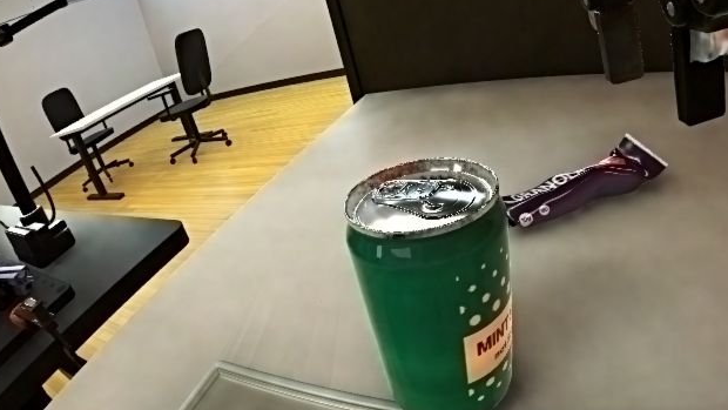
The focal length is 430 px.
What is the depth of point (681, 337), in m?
0.161
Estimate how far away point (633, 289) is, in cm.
19.9
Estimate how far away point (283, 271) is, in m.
0.304
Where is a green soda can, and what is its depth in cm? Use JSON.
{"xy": [430, 303], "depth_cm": 12.8}
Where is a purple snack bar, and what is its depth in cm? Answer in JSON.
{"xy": [573, 193], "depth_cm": 26.6}
